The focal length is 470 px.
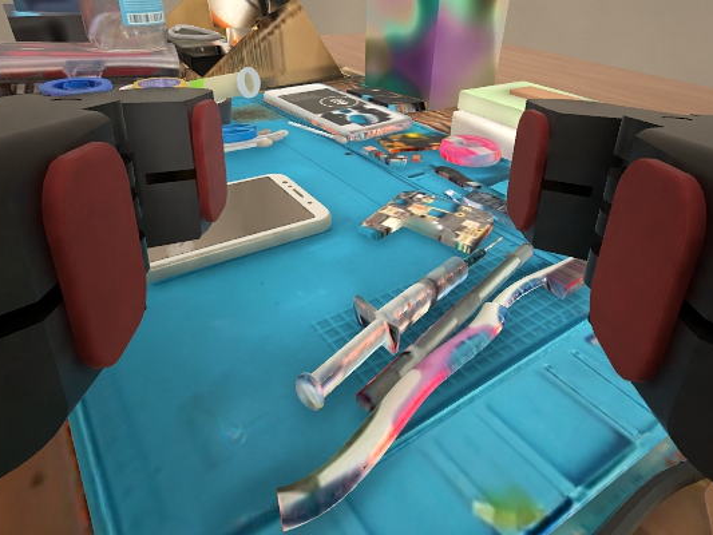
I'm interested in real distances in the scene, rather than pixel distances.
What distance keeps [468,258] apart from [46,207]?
190 mm

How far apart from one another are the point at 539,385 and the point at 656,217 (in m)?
0.119

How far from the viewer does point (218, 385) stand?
17.2 cm

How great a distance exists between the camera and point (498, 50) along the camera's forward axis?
0.483 metres

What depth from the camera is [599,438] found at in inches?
6.15

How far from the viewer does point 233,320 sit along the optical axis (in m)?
0.202

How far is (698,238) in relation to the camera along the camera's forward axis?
0.203ft

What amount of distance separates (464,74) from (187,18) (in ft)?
1.402

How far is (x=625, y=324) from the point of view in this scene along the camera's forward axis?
7.7 centimetres

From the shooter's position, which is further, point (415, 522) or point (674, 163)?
point (415, 522)

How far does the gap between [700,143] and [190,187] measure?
0.115 m

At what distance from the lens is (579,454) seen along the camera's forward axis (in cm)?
15.1

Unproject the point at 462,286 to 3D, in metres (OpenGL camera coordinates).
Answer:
(0.051, -0.009, -0.225)

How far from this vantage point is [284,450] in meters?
0.151

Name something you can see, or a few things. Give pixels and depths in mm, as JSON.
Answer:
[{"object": "clear syringe", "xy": [422, 298], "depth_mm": 196}, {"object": "clear tool case", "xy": [51, 63], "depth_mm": 412}, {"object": "white phone housing", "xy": [312, 99], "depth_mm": 453}, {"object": "phone motherboard", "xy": [459, 218], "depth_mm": 272}, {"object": "thin grey rod", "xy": [403, 367], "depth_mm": 170}]

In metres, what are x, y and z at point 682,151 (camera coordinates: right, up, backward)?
(0.049, 0.017, -0.070)

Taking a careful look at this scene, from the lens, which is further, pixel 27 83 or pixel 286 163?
pixel 27 83

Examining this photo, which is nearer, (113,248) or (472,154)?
(113,248)
